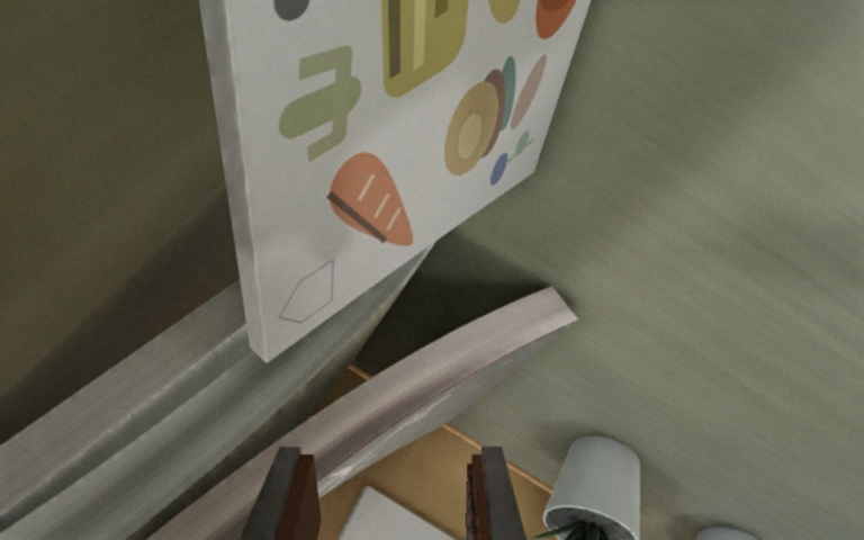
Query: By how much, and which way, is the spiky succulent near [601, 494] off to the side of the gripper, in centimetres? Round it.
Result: right: 11 centimetres
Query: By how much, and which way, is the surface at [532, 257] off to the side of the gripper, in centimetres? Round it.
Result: right: 6 centimetres
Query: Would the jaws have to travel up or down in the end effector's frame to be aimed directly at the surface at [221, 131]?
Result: up
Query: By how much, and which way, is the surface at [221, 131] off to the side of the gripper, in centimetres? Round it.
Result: left: 4 centimetres
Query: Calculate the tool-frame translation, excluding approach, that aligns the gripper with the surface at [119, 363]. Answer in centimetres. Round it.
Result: left: 10 centimetres, down: 2 centimetres
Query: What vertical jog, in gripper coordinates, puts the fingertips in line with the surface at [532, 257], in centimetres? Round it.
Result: down: 3 centimetres
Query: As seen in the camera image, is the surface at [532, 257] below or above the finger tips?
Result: above
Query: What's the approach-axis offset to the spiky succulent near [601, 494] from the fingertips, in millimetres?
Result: 169 millimetres
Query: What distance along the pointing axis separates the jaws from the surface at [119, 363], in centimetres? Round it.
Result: 8 centimetres
